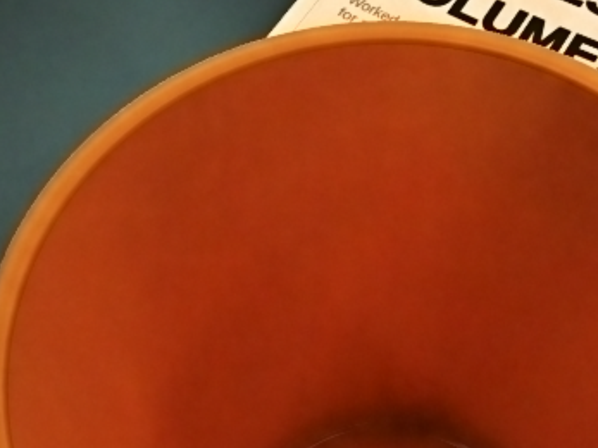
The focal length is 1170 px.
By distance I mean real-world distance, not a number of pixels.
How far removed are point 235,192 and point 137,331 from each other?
0.020 metres

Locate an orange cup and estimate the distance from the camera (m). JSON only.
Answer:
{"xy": [547, 355], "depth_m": 0.157}

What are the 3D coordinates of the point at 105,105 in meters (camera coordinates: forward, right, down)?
(0.447, -0.072, -0.044)

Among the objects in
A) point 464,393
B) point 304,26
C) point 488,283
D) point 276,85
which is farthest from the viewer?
point 304,26

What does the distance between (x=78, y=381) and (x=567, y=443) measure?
0.238 feet

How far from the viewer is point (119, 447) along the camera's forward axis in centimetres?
13.8

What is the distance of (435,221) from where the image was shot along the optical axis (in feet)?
0.494

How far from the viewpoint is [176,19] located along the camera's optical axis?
46.9cm

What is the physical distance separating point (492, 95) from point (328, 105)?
1.9 centimetres

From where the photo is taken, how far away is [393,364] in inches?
6.97

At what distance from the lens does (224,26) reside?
465 millimetres

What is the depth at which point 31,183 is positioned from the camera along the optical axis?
0.430 metres

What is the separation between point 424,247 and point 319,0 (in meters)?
0.269

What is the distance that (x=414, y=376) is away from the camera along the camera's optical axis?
179 millimetres

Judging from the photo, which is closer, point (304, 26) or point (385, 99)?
point (385, 99)

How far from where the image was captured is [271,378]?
171 mm

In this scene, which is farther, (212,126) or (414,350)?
(414,350)

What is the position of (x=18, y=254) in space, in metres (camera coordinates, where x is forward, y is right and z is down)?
(0.116, -0.027, 0.003)
